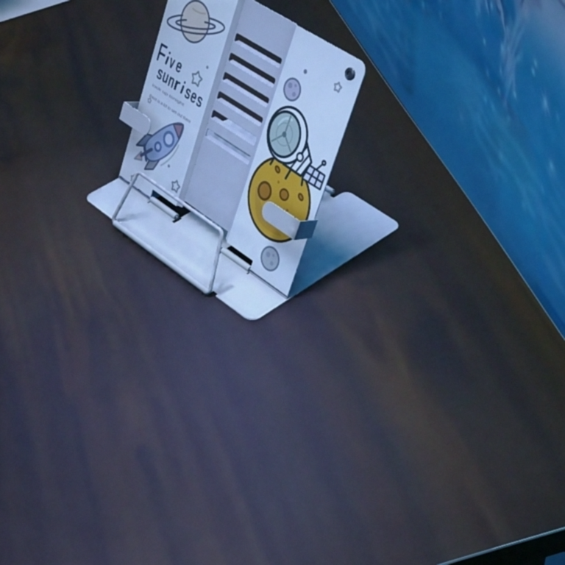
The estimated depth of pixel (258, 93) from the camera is 120 cm.
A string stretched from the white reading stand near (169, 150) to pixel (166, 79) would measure 6 cm.
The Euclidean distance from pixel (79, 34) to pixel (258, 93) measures 20 cm.
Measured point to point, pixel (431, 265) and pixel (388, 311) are 6 cm apart.
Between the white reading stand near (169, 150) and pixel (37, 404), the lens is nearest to pixel (37, 404).
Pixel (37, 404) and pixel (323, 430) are 20 cm apart.
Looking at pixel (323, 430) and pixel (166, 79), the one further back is pixel (166, 79).
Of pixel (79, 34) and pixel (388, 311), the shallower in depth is pixel (388, 311).
